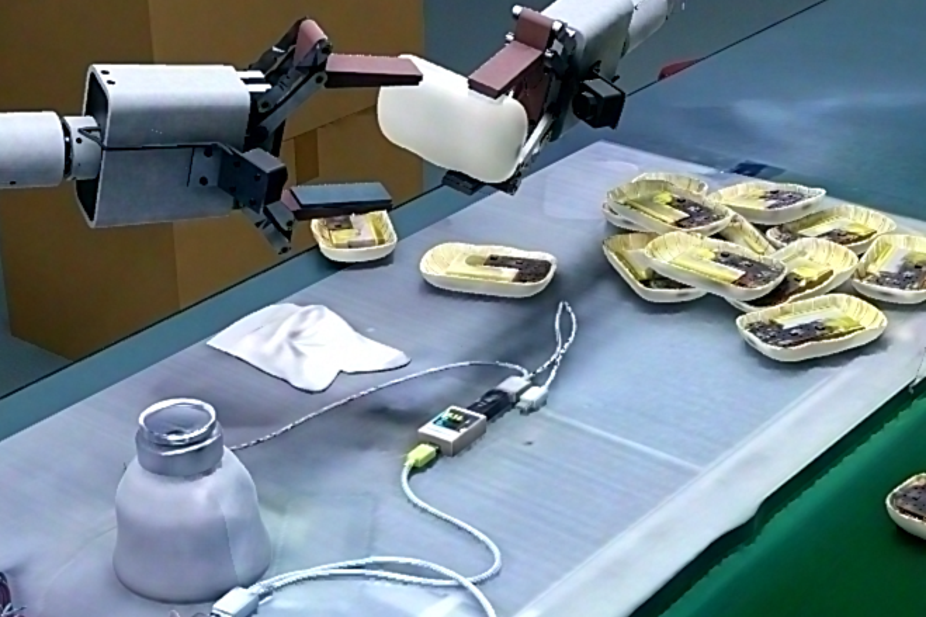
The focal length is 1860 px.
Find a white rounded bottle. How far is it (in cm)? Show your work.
Position in the image: (187, 513)
Opposite edges: (192, 399), (192, 603)
Span in pixels = 603 - 399 = 204 px
Real span ≈ 11.0 cm
Depth = focal length × real span / span in pixels = 1860 × 11.0 / 204 = 100.3 cm
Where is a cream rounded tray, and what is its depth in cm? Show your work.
Position in the image: (461, 125)
Opposite edges: (380, 90), (520, 152)
Span in pixels = √((520 - 380)² + (152 - 90)²) = 153 px
Real span ≈ 9.4 cm
Depth = focal length × real span / span in pixels = 1860 × 9.4 / 153 = 114.3 cm
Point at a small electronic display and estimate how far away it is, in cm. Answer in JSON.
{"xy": [441, 430], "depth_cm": 114.5}
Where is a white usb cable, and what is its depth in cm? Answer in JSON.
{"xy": [420, 454], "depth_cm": 112.6}
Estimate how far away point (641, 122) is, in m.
1.666
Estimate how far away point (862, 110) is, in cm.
167.8
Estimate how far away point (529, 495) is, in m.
1.097
